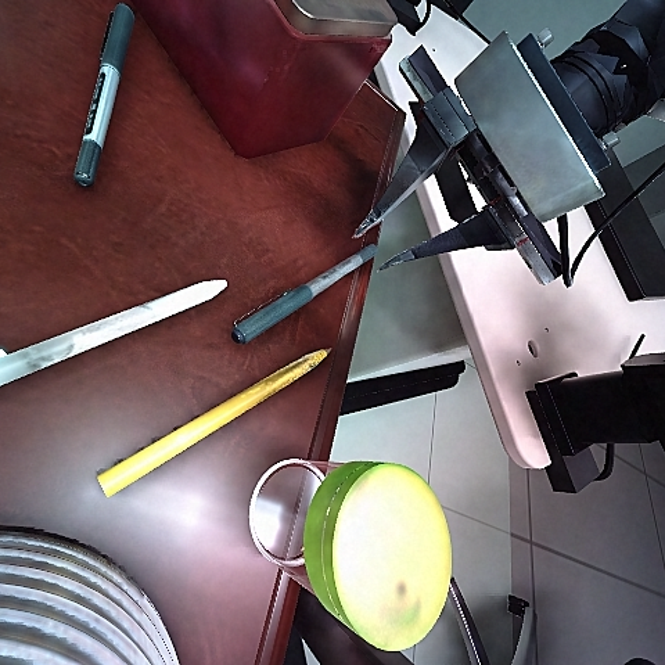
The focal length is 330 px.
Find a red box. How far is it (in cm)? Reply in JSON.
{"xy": [272, 103], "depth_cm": 18.6}
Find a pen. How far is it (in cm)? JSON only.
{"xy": [340, 273], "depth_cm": 21.9}
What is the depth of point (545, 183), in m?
0.130
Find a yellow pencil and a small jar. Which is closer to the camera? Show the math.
Yellow pencil: pixel (247, 396), depth ≈ 16.3 cm
Small jar: pixel (349, 529), depth ≈ 9.5 cm
Depths: 9.5 < 16.3
Answer: small jar
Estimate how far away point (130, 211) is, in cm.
17.4
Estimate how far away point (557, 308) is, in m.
0.411
